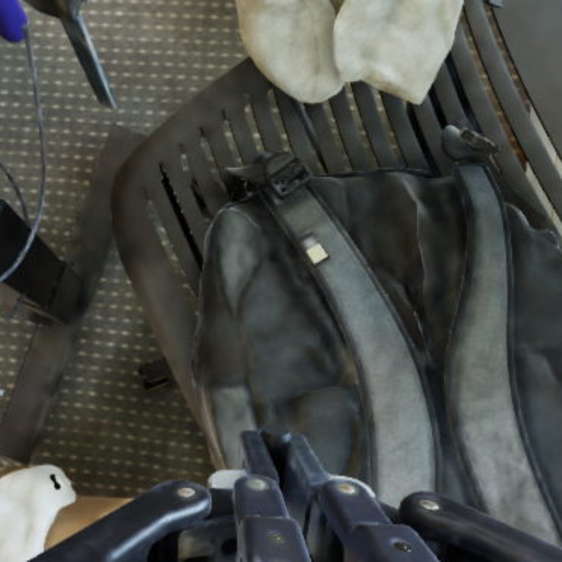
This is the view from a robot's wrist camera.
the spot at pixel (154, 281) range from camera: 19 inches.
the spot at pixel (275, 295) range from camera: 17 inches.
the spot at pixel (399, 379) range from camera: 16 inches.
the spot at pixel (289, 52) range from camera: 19 inches.
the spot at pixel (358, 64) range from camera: 19 inches.
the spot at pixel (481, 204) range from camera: 18 inches.
